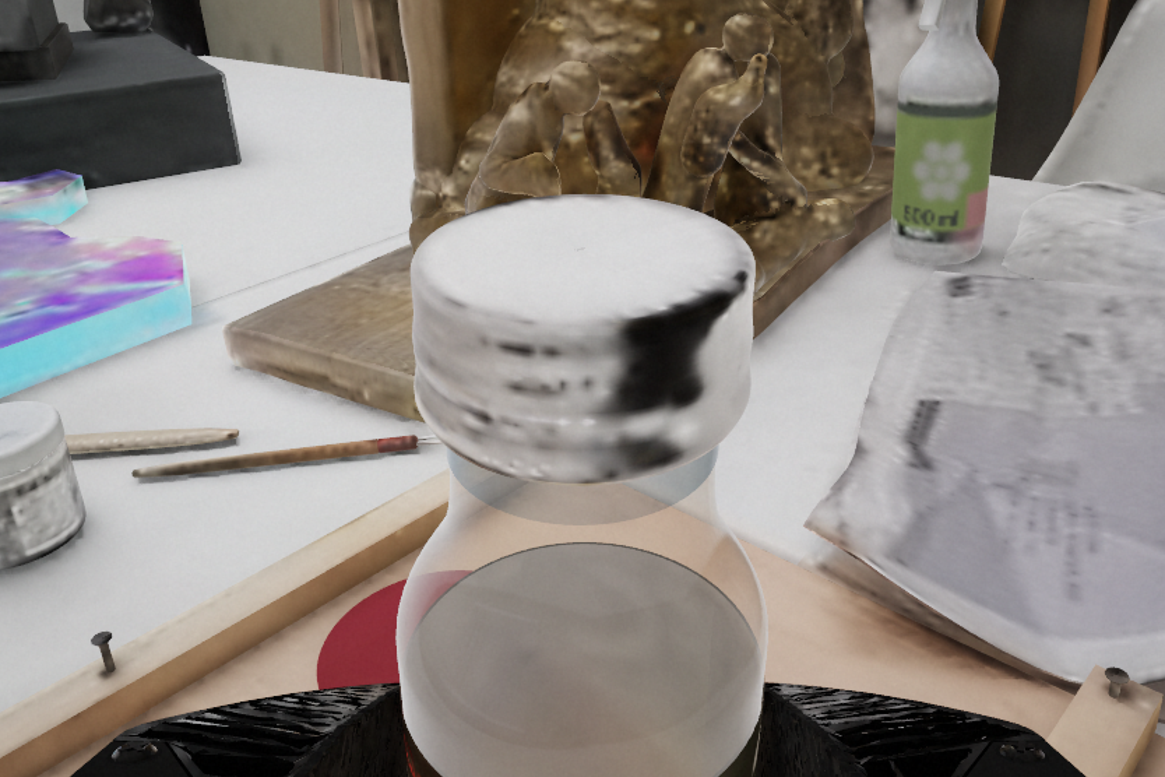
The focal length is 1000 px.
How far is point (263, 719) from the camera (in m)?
0.129
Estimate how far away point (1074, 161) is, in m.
1.618
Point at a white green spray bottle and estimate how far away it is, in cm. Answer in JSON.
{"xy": [956, 109], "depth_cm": 69.0}
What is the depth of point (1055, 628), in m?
0.375
